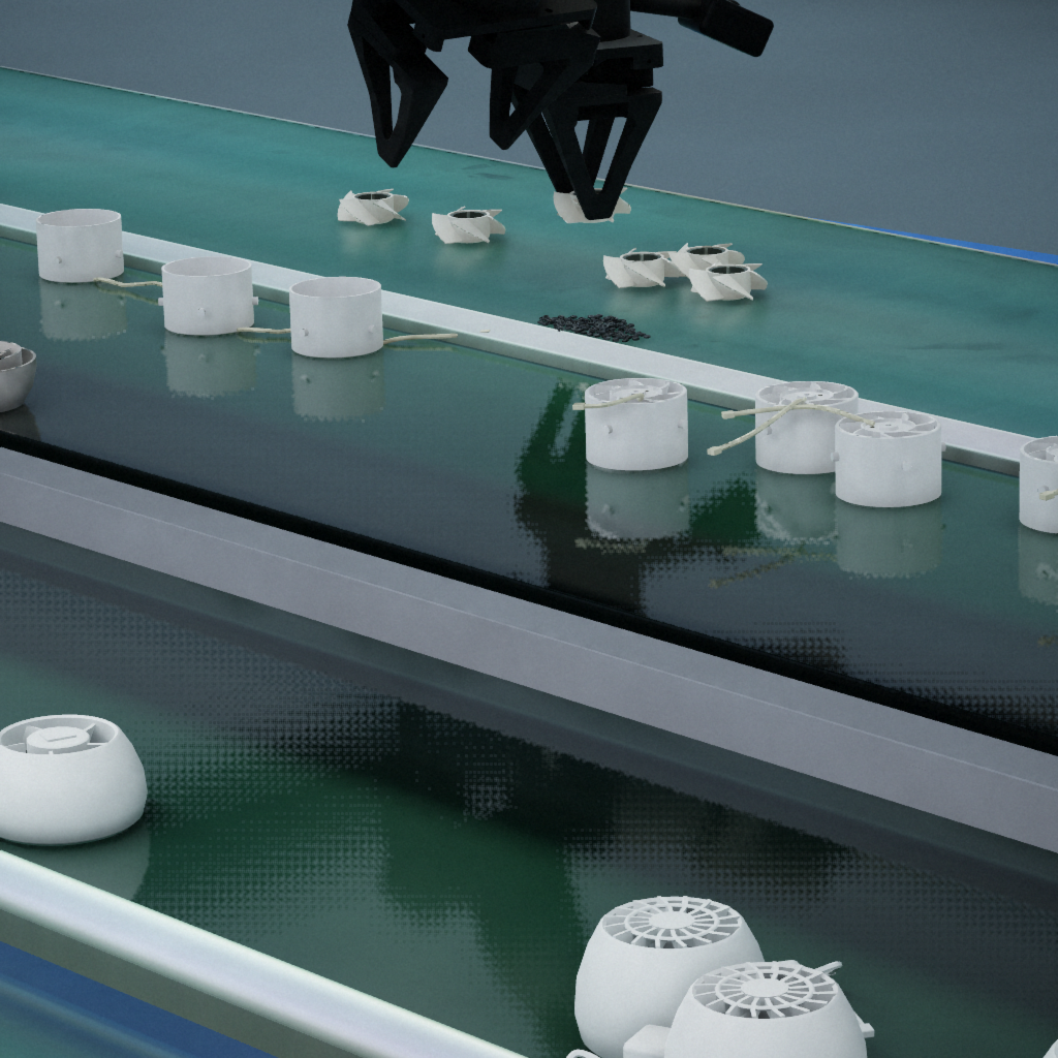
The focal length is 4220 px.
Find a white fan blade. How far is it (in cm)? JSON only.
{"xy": [722, 288], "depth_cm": 236.2}
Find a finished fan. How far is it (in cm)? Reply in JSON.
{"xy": [75, 761], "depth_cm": 164.2}
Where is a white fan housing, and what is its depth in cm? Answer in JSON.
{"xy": [316, 314], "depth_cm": 227.6}
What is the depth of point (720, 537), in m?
1.94
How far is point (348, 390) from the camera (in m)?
2.22
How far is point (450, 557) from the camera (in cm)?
192.0
